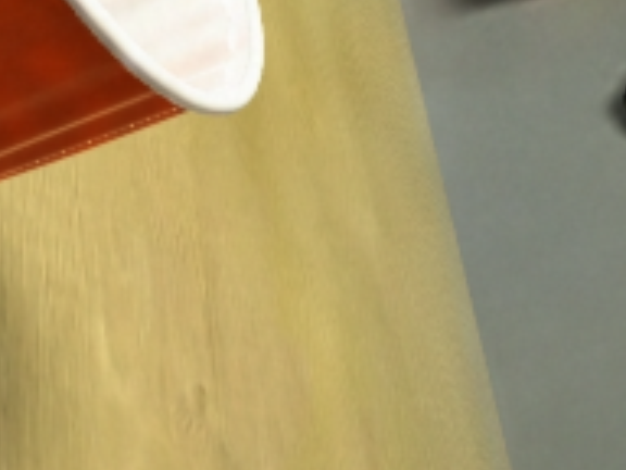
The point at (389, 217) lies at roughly twenty-nine inches from the camera.
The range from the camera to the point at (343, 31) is thirty-two inches.
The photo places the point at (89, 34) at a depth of ten inches.
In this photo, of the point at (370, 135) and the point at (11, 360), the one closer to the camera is the point at (11, 360).
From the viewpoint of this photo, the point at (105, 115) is eleven inches away.
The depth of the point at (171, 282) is twenty inches.
